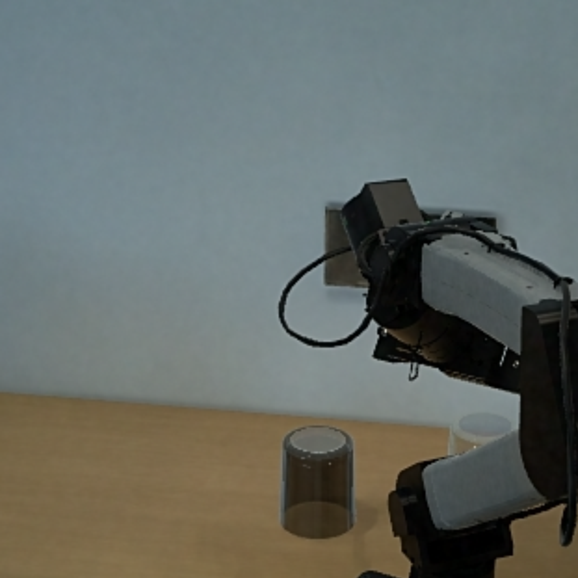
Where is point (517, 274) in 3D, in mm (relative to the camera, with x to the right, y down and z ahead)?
(159, -10, 1114)

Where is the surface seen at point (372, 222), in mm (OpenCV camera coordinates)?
(69, -55, 1317)

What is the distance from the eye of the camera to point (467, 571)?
1.272 metres

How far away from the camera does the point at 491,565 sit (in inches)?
50.61

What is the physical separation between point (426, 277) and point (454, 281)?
0.113ft

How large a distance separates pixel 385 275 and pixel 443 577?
248mm

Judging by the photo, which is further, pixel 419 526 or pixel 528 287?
pixel 419 526

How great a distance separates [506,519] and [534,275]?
200 mm

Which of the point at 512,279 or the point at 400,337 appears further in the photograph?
the point at 400,337

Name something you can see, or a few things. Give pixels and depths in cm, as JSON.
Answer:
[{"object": "translucent cup", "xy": [311, 471], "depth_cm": 146.1}]

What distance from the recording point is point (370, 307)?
1.250 metres

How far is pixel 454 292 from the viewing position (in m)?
1.176

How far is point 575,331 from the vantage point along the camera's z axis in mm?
1024

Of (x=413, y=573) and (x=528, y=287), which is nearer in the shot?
(x=528, y=287)

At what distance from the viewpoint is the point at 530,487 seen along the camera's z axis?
3.584 ft

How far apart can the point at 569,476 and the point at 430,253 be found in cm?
26.7

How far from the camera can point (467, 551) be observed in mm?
1280

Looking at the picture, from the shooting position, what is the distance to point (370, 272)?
4.156 ft
